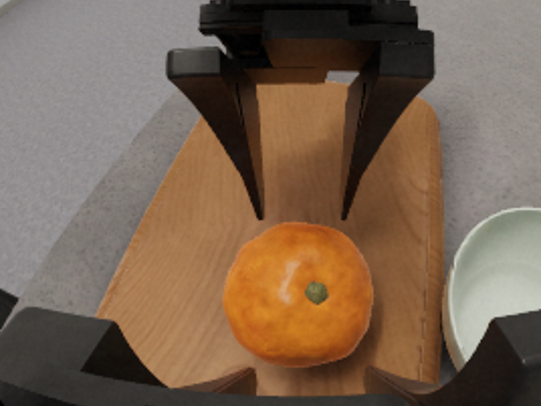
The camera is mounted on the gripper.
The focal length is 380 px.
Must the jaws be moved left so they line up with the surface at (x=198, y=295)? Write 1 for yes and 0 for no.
1
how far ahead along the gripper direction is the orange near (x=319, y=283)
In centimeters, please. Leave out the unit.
2.2
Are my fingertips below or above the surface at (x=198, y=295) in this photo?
below
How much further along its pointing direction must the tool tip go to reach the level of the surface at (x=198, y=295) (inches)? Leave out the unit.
3.0
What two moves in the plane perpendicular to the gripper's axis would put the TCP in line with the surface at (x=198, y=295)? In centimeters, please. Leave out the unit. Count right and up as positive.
(-6.9, -1.9)
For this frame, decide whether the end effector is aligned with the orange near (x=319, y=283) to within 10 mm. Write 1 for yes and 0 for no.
0
